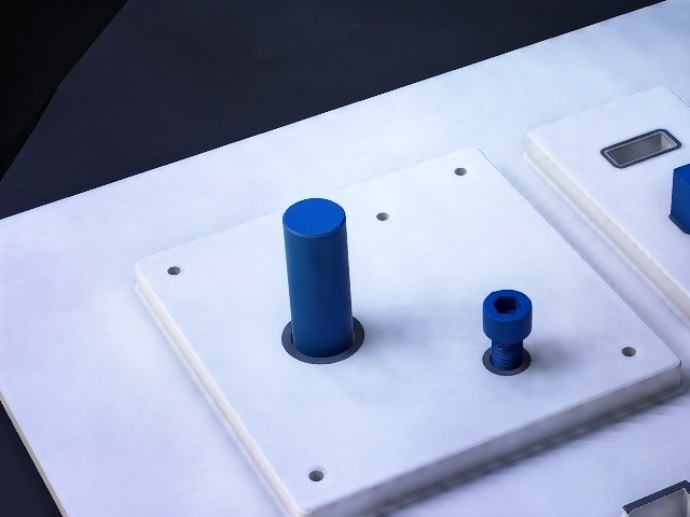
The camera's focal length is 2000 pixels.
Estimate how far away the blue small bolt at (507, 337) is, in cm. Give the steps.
Physical size ~ 2.2 cm
Endpoints: (507, 290), (507, 370)
Size in the image = 370 - 290 = 80 px
Depth = focal length * physical size / size in the image = 2000 * 2.2 / 80 = 55.0 cm
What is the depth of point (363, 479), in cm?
49.0
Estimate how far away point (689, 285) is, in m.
0.540
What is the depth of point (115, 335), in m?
0.550
